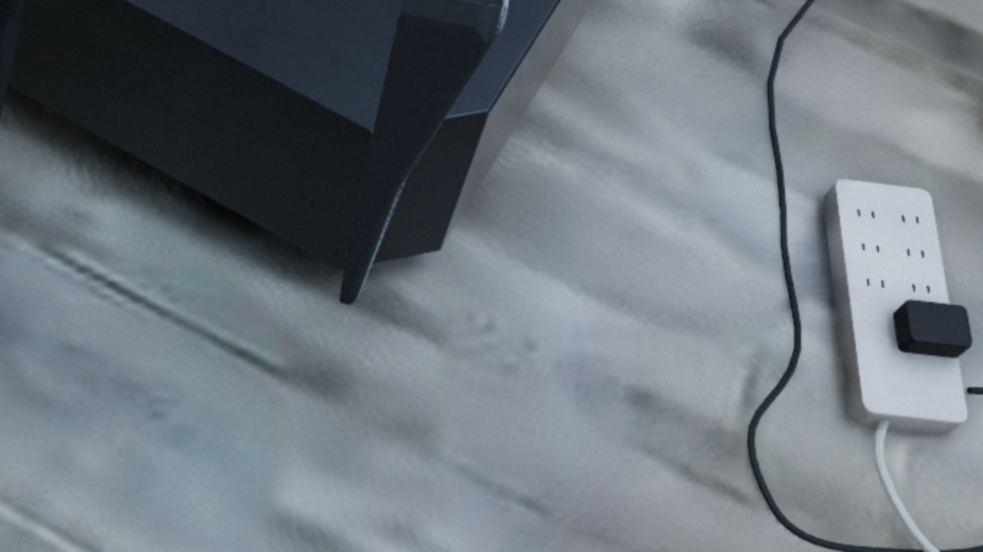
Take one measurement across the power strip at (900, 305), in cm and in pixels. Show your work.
Actual span ≈ 9.6 cm
Edges: (837, 313), (948, 300)
Span in the image = sqrt((948 - 837)^2 + (313 - 300)^2) = 112 px
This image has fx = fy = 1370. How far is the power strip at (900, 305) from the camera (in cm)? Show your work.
Depth = focal length * actual span / span in the image = 1370 * 9.6 / 112 = 117.4 cm
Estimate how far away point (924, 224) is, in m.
1.230
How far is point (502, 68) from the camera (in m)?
0.988
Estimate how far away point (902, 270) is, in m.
1.203
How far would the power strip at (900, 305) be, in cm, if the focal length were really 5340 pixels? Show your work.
Depth = focal length * actual span / span in the image = 5340 * 9.6 / 112 = 457.7 cm
